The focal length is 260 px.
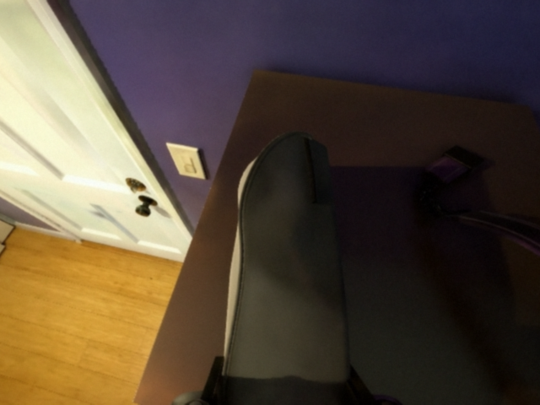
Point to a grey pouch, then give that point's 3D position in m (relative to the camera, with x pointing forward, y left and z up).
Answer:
(302, 317), at (0.121, -0.015, -0.053)

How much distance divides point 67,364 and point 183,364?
1.81m

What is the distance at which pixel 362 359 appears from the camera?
207 millimetres

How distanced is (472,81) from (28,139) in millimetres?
1089

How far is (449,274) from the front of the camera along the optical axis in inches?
9.58

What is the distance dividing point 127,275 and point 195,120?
1.53 metres

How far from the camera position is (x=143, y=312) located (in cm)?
156.0

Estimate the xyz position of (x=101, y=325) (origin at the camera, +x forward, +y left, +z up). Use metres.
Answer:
(1.515, 1.026, -0.747)

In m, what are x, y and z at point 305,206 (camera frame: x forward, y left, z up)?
(0.139, -0.019, -0.002)

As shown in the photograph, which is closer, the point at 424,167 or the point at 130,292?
the point at 424,167

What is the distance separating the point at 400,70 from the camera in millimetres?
370

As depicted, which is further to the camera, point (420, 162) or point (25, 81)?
point (25, 81)

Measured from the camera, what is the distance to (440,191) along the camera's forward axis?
0.29 m

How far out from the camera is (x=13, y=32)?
417mm

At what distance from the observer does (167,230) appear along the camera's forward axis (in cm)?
118.0

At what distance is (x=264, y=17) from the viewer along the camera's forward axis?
340 millimetres

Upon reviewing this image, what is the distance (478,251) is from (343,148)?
16.3 cm

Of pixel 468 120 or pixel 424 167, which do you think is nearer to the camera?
pixel 424 167
